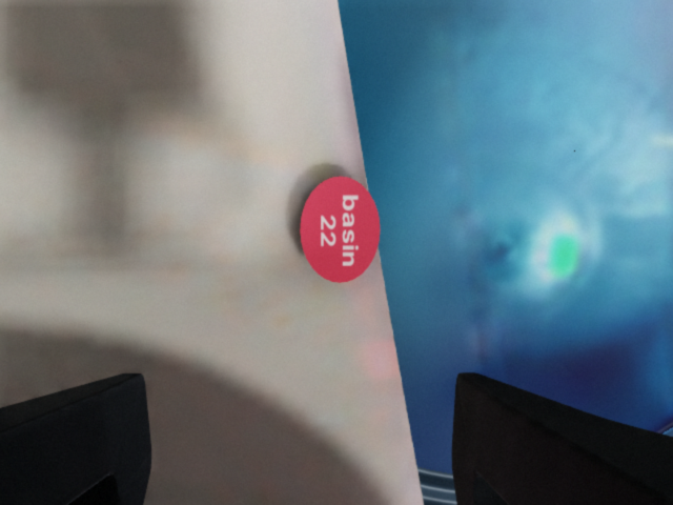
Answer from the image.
does the point at (x=141, y=370) exceed 5 inches in distance from the camera
yes
What's the camera's distance to the small red sticker label at (x=326, y=217) (inches)? A rough figure will do. Just the number.
6
What's the range from the camera to the point at (x=436, y=116) (inches)? A rough figure will do. Just the number.
15
What's the range from the camera to the point at (x=388, y=497) (inches)? A rough figure will do. Just the number.
8
How far does the camera sit from the point at (x=78, y=461) (inches)? A rough figure will do. Just the number.
3
Is the point at (x=279, y=13) in excess of 8.7 inches from the lens?
no
Where along the depth axis is the point at (x=305, y=89), counting from the camera (inches)? A rough figure will do. Just the number.
6
